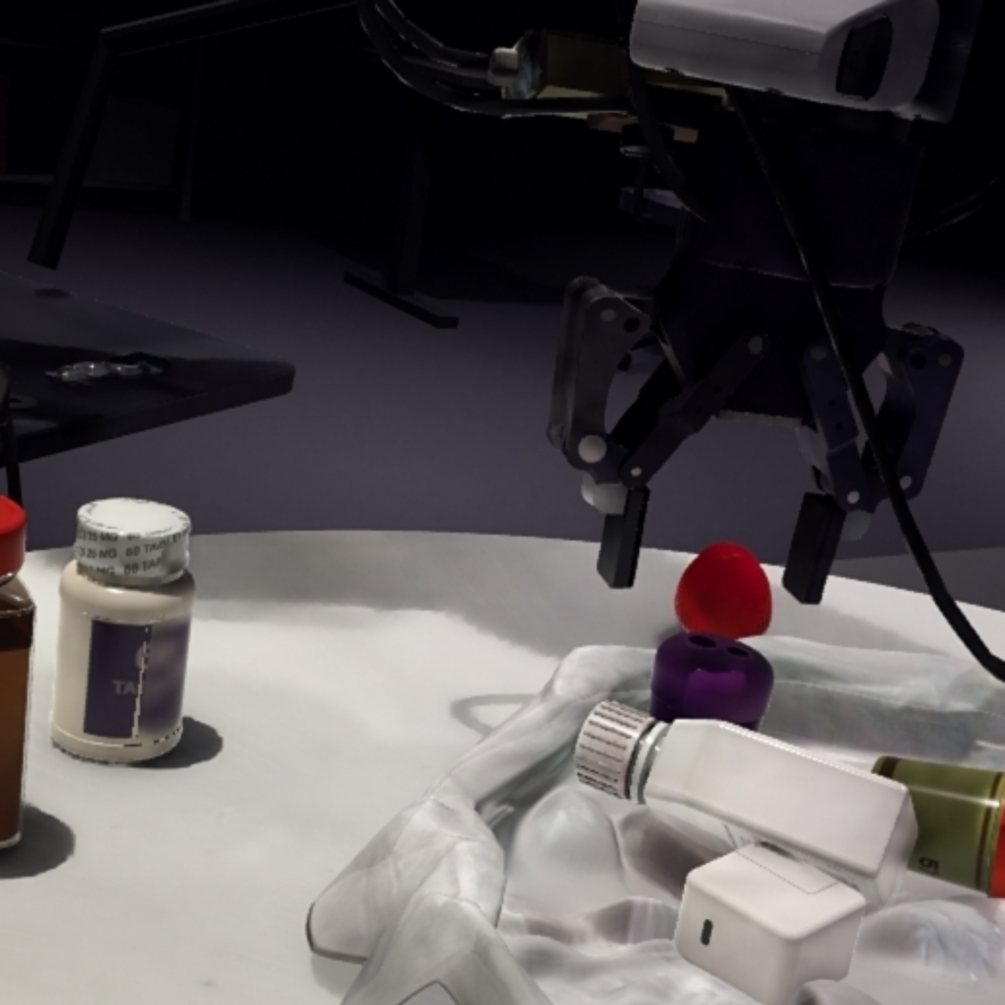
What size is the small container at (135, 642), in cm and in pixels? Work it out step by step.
Physical span ≈ 6.7 cm
Opposite edges: (114, 761), (128, 577)
Apparent span = √((128 - 114)² + (761 - 577)²) = 185 px
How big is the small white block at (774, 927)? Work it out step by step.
Physical span ≈ 6.0 cm
Opposite edges: (686, 877), (849, 970)
Apparent span = √((849 - 686)² + (970 - 877)²) = 188 px
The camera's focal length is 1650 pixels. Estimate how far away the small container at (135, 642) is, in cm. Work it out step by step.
Depth = focal length · physical span / apparent span = 1650 · 6.7 / 185 = 59.8 cm
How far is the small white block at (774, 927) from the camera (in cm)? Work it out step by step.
Depth = focal length · physical span / apparent span = 1650 · 6.0 / 188 = 52.7 cm
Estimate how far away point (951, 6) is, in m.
0.504
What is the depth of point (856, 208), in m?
0.523
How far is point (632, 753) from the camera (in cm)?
56.9
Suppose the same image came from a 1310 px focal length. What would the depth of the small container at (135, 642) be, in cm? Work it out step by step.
Depth = focal length · physical span / apparent span = 1310 · 6.7 / 185 = 47.4 cm
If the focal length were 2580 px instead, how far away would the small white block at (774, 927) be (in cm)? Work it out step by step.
Depth = focal length · physical span / apparent span = 2580 · 6.0 / 188 = 82.3 cm
